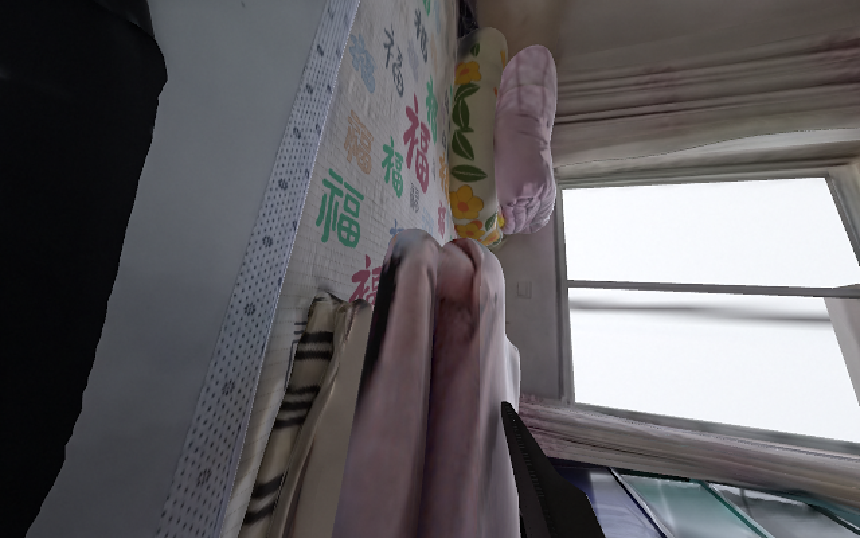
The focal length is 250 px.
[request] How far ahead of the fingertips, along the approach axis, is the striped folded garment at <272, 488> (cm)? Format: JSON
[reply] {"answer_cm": 5.0}
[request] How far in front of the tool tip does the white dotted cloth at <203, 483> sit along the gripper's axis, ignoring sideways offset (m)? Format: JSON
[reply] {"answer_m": 0.022}
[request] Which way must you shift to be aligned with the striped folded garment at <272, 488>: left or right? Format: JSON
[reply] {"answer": "left"}
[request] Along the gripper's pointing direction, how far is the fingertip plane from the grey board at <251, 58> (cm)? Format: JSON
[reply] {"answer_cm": 18.1}
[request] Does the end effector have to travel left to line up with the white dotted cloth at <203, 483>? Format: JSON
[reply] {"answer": true}
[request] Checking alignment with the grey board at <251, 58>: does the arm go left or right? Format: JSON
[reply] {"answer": "left"}
